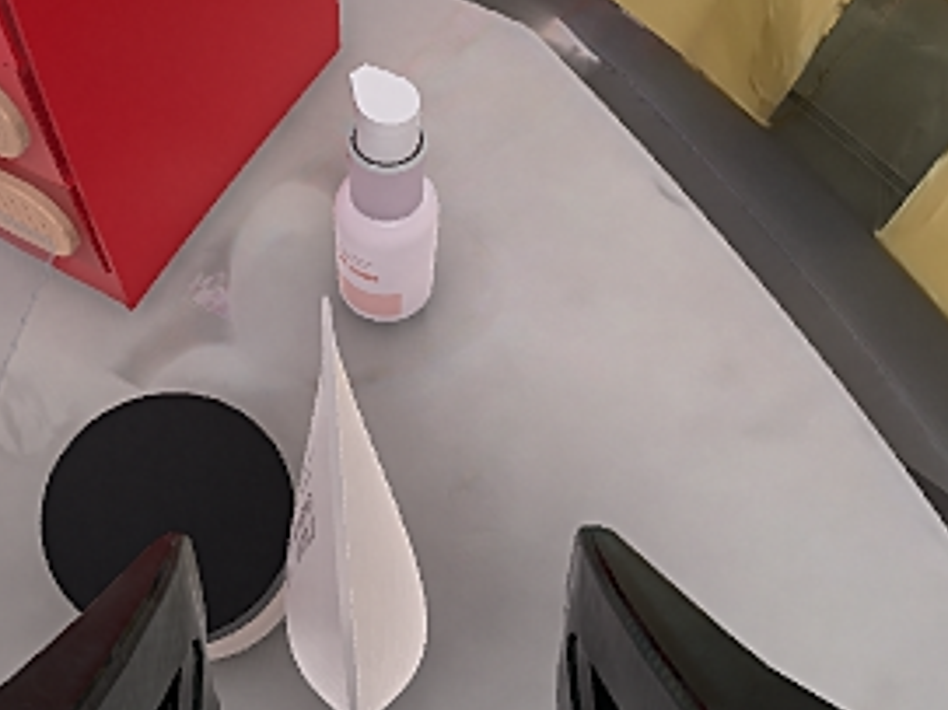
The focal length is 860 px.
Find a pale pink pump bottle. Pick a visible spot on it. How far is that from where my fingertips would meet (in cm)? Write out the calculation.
Where the fingertips would meet: pixel (378, 581), depth ≈ 9.6 cm
Pale pink pump bottle: pixel (376, 211), depth ≈ 28.7 cm
Ahead = object depth - fingertip depth = 28.7 - 9.6 = 19.1 cm
Right of the fingertips ≈ -0.3 cm
Down from the fingertips ≈ -6.3 cm
Distance = √(ahead² + right² + down²) = √(19.1² + (-0.3)² + (-6.3)²) = 20.1 cm
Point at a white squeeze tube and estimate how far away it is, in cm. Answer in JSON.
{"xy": [334, 585], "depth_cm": 13.5}
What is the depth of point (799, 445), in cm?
31.2
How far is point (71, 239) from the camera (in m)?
0.299
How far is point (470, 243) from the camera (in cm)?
36.0
